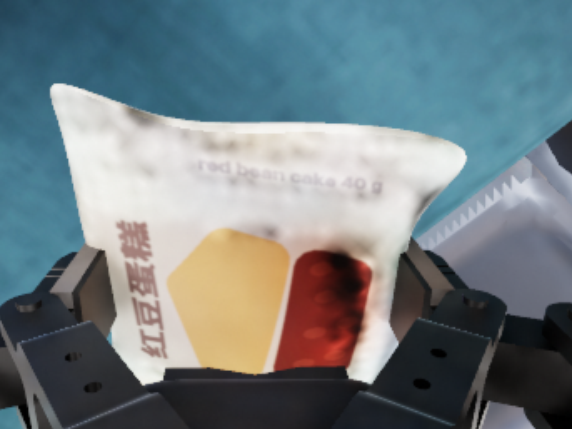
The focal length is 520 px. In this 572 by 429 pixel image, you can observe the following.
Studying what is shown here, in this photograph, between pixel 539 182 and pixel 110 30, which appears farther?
pixel 539 182

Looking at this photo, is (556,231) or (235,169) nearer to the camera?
(235,169)

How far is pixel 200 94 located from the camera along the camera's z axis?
219mm

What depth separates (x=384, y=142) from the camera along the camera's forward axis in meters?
0.122

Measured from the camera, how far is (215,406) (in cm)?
7.8

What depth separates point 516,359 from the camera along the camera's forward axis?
0.347 feet

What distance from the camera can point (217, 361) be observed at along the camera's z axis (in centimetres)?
14.8

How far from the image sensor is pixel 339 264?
0.431 feet

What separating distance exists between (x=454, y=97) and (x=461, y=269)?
0.232 metres

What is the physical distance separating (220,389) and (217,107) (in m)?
0.159

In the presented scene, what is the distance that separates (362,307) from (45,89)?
15.9 centimetres

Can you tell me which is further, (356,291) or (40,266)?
(40,266)

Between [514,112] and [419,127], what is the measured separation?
0.041 metres

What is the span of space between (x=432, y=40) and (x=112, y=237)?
0.154 metres

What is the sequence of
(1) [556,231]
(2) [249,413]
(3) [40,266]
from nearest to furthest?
(2) [249,413]
(3) [40,266]
(1) [556,231]

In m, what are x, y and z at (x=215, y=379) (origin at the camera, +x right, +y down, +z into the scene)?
(-0.012, 0.027, 0.085)

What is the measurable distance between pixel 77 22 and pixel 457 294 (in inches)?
6.82

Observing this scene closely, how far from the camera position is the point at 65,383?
7.3cm

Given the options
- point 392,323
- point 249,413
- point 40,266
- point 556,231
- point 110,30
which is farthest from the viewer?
point 556,231

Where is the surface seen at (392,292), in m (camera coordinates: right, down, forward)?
(0.028, 0.021, 0.140)

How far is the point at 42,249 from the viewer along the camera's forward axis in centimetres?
24.8

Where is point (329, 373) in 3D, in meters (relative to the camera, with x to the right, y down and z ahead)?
(0.007, 0.027, 0.089)

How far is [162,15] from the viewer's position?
0.203 m
